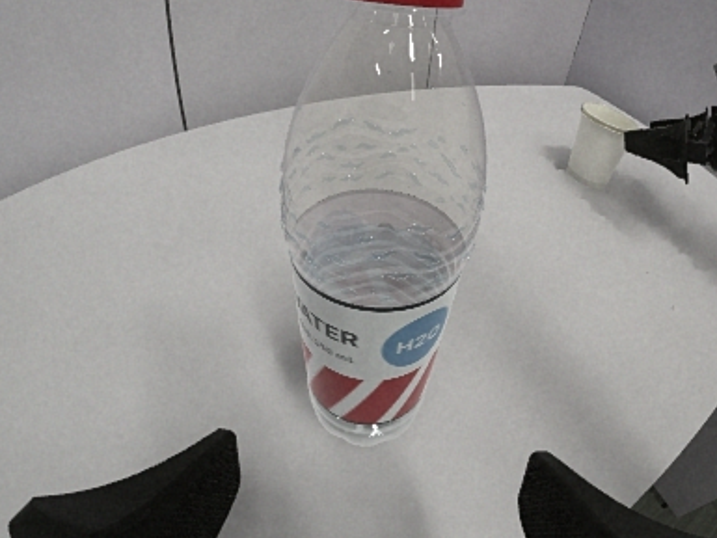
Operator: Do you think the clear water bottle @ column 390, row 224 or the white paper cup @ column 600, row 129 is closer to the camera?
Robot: the clear water bottle
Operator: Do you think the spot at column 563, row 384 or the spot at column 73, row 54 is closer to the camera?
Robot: the spot at column 563, row 384
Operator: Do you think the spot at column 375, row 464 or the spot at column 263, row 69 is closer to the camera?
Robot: the spot at column 375, row 464
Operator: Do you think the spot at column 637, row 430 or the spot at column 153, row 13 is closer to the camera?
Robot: the spot at column 637, row 430
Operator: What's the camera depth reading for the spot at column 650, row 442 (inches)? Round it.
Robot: about 8 in
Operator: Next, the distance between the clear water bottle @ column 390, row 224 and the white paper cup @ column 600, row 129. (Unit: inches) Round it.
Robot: about 16 in
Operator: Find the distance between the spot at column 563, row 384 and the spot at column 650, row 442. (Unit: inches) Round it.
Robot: about 3 in
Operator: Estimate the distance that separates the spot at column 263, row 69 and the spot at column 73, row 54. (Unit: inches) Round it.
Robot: about 10 in
